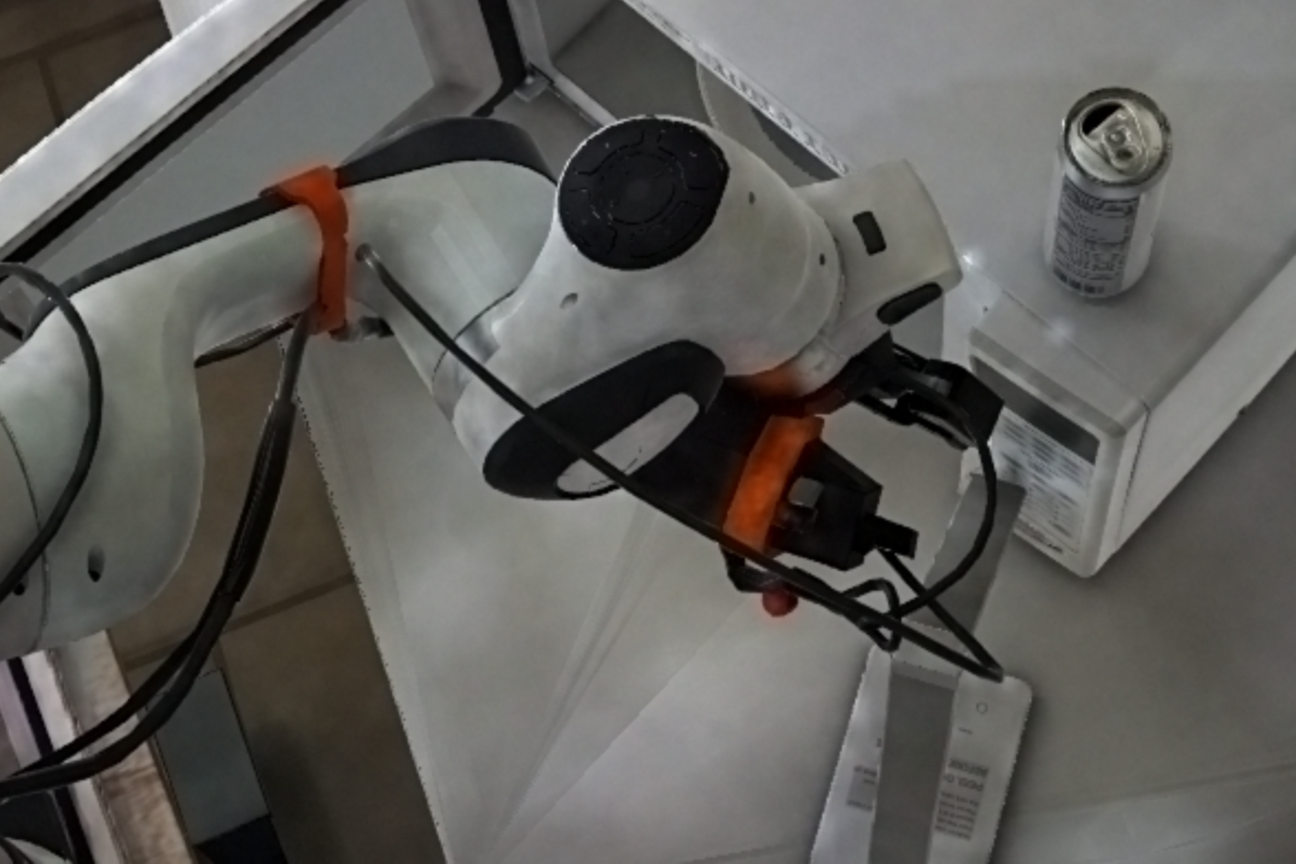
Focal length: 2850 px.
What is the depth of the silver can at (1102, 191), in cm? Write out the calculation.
Physical size ≈ 5.5 cm
Edges: (1051, 183), (1161, 201)
Size in pixels = √((1161 − 1051)² + (201 − 183)²) = 111 px
Distance from the camera = focal length × physical size / size in pixels = 2850 × 5.5 / 111 = 141.2 cm
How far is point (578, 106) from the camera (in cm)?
192.7
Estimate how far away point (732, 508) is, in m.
1.292
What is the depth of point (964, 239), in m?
1.560
